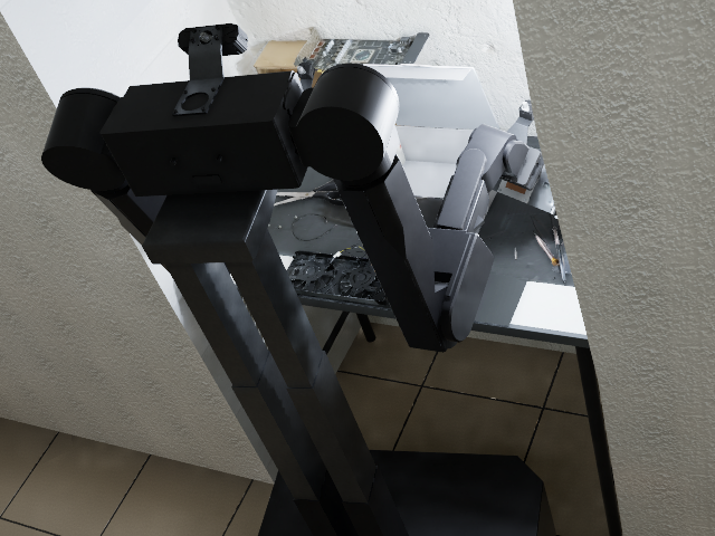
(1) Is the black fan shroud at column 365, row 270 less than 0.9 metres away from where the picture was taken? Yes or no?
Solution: No.
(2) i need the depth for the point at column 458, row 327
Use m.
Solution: 1.54 metres.
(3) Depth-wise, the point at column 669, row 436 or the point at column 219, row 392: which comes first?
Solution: The point at column 669, row 436.
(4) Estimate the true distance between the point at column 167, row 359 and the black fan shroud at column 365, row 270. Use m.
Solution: 0.61 metres.
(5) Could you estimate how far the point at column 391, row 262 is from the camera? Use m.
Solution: 1.45 metres.
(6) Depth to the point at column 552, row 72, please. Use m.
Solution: 1.30 metres.
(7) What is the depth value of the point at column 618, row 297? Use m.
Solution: 1.57 metres.
